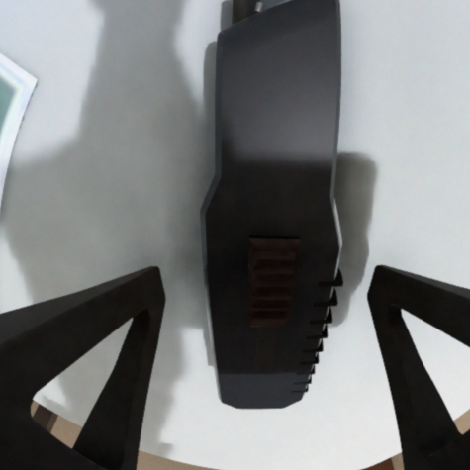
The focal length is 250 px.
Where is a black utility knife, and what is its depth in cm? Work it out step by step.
Pixel: (277, 165)
Opposite edges: (214, 168), (336, 167)
Size in pixels = √((336 − 214)² + (168 − 167)²) = 122 px
True size ≈ 2.7 cm
Depth = focal length × true size ÷ size in pixels = 250 × 2.7 ÷ 122 = 5.5 cm
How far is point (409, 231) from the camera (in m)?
0.080
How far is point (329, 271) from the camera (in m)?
0.062
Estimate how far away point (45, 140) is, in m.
0.063
